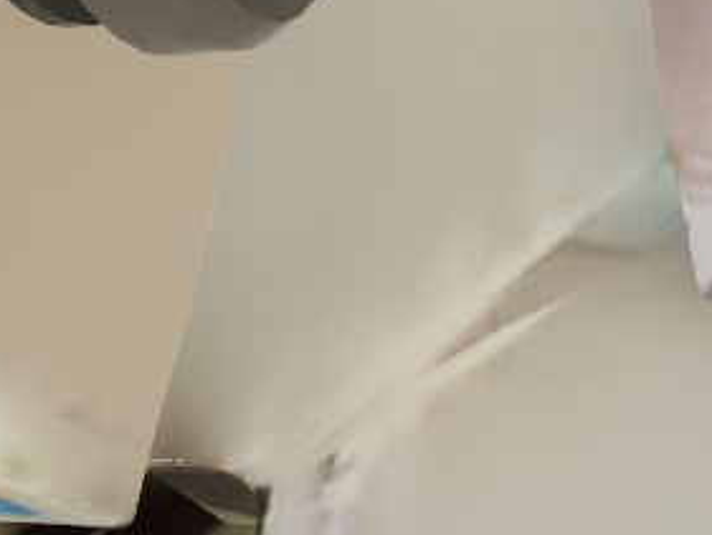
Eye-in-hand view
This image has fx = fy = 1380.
Query: Guess how far the spot at x=44, y=422 is from the lens.
Result: ~18.7 centimeters
Query: Guess how far the spot at x=155, y=290 is from the lens.
Result: ~21.3 centimeters
Query: Guess how far the spot at x=110, y=417 is from the lens.
Result: ~20.3 centimeters
